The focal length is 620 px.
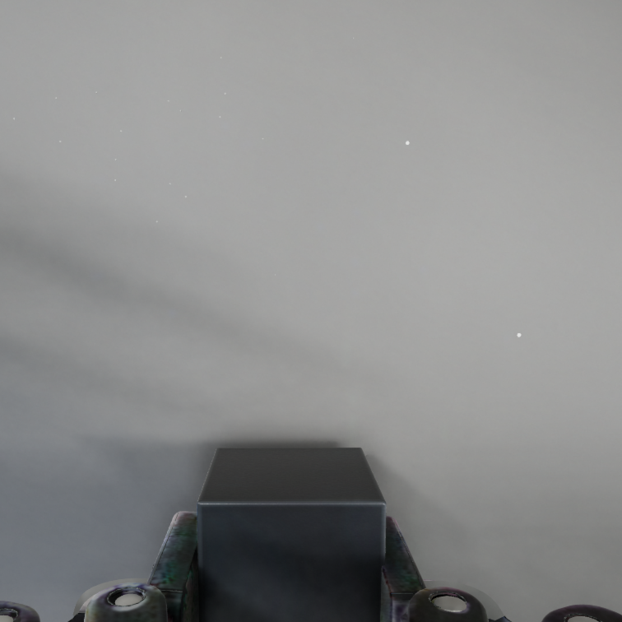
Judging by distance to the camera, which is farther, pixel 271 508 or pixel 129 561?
pixel 129 561

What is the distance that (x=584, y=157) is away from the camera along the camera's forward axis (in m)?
0.155

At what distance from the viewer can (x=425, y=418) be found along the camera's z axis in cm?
15.5

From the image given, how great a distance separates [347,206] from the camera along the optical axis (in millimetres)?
152

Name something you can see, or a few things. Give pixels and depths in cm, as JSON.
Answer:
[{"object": "black cube", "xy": [271, 548], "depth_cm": 11.2}]

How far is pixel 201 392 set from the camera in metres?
0.152

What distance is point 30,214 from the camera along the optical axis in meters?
0.148

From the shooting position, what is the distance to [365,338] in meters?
0.153

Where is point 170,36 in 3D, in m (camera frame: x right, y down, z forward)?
(-0.033, -0.064, 0.148)

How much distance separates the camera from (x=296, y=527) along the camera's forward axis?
0.368 ft

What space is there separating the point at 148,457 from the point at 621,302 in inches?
4.85

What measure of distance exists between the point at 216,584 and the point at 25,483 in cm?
6.7

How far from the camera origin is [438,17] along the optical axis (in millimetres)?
151

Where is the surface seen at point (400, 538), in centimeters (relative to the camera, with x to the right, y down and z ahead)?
(1.8, 4.7, 12.6)

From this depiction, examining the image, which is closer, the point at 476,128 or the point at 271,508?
the point at 271,508

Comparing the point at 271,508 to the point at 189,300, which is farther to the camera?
the point at 189,300

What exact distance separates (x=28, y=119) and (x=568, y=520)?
0.166 m

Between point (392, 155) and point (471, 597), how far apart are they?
99 millimetres
